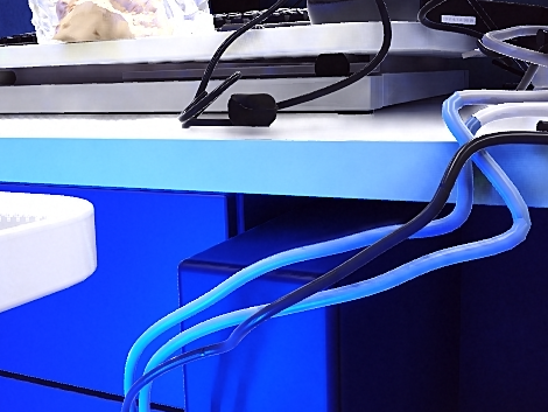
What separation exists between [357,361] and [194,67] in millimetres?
245

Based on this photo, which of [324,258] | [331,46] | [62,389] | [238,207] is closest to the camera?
[331,46]

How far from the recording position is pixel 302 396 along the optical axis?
1.553ft

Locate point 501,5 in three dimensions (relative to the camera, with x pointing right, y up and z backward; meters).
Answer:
(0.171, 0.151, -0.535)

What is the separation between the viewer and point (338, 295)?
0.912 feet

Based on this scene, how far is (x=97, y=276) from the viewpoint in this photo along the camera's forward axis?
2.134 ft

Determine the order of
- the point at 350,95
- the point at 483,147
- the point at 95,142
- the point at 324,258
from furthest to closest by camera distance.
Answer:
the point at 324,258, the point at 350,95, the point at 95,142, the point at 483,147

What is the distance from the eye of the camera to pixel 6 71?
1.933 ft

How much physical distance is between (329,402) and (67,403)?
0.343 meters

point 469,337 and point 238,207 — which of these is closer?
point 238,207

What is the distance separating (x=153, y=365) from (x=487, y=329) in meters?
0.632

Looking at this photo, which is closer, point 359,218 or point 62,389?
point 359,218

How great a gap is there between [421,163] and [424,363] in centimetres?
45.4

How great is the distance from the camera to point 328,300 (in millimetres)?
281

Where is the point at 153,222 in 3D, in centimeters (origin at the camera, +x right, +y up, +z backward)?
(-10.5, -1.4, -61.2)

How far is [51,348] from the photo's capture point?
0.693 meters

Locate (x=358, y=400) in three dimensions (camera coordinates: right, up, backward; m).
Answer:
(0.060, -0.139, -0.504)

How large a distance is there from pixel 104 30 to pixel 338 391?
0.982 ft

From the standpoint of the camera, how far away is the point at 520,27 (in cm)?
42.7

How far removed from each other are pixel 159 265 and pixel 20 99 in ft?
0.595

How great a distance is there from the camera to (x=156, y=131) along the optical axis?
37.5cm

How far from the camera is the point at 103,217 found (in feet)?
2.083

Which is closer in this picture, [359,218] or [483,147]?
[483,147]
